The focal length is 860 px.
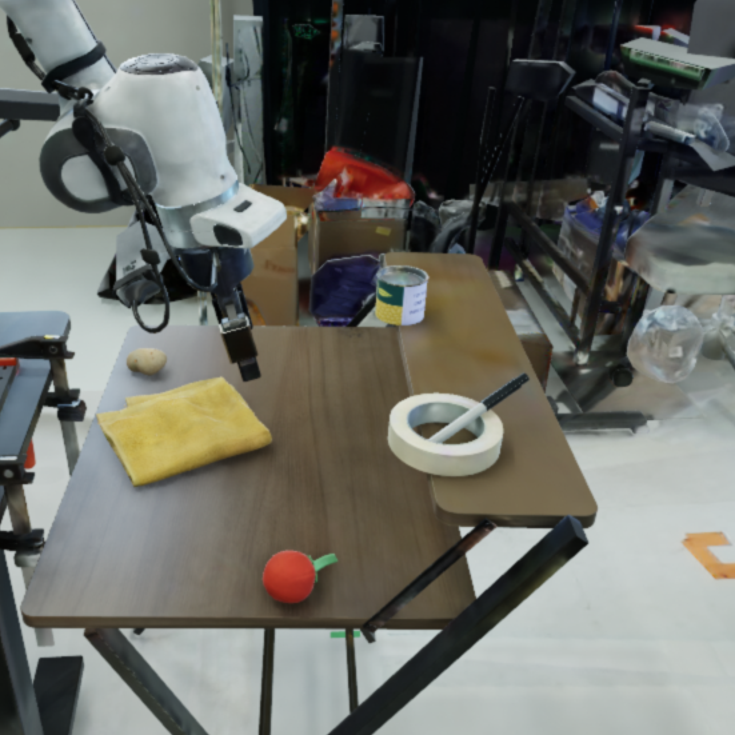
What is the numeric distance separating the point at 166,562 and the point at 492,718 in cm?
94.0

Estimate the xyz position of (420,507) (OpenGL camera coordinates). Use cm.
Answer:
(5.9, -15.9, -98.9)

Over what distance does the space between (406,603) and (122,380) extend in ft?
1.895

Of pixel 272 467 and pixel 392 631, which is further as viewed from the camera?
pixel 392 631

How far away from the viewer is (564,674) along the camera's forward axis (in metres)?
1.695

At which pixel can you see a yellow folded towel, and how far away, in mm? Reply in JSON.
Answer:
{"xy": [191, 434], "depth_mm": 1054}

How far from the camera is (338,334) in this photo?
1357 millimetres

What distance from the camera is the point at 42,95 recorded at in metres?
1.213

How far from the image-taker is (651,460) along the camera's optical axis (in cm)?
233.7

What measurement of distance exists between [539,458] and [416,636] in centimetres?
100.0

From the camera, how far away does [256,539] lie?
92.5cm

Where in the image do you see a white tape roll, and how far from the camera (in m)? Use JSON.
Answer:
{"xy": [439, 460], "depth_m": 0.817}

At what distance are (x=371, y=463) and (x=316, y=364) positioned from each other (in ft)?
0.836

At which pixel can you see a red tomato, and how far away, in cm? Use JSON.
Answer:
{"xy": [290, 578], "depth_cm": 81.9}

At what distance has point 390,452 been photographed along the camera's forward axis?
1.081 meters

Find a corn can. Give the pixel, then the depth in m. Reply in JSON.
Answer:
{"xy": [399, 288], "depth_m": 1.079}

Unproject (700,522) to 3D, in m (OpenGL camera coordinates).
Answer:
(0.794, -0.371, -2.125)

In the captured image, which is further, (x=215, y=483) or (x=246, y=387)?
(x=246, y=387)

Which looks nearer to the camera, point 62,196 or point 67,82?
point 62,196

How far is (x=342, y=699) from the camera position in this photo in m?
1.606

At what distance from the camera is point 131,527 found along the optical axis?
0.930m
